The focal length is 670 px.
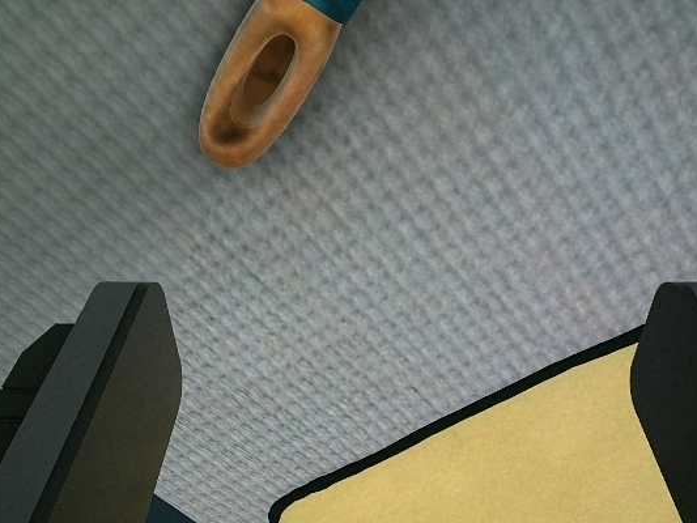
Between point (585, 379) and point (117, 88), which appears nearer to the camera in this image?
point (117, 88)

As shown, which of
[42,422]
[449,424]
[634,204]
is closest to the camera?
[42,422]

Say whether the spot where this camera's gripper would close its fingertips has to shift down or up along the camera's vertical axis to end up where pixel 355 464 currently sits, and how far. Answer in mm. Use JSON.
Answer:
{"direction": "down", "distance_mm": 102}

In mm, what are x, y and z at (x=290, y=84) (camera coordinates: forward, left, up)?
(217, 19, 58)

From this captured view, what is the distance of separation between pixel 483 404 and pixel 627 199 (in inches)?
5.05

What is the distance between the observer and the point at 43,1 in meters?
0.222

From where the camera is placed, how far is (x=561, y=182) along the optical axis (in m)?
0.257

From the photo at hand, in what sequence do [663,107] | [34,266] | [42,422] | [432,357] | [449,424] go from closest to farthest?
[42,422] < [663,107] < [34,266] < [432,357] < [449,424]

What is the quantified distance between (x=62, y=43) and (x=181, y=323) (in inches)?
5.16

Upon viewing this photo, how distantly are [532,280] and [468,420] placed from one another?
3.74 inches

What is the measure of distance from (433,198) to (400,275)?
0.041 m

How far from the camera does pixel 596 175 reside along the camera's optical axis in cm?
25.5

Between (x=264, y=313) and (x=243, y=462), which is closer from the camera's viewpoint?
(x=264, y=313)

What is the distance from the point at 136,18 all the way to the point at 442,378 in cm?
20.8

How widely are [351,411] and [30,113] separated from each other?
20.1 cm

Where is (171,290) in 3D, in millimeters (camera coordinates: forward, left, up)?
(297, 78, -13)

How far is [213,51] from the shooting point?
0.755ft

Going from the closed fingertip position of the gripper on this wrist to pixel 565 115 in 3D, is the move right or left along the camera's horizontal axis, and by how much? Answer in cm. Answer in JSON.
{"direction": "right", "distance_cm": 7.1}

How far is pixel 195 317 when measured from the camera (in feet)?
1.004

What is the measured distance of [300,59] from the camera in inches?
8.34

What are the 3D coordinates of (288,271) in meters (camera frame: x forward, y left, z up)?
(0.288, 0.026, -0.004)

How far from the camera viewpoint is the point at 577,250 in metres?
0.276

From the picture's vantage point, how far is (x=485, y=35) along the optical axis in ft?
0.733

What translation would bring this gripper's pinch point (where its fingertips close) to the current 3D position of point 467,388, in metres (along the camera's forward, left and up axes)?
(0.241, -0.051, -0.054)

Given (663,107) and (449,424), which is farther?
(449,424)

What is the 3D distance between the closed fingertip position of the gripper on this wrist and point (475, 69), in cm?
16.5

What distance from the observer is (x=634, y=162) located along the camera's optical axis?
251mm
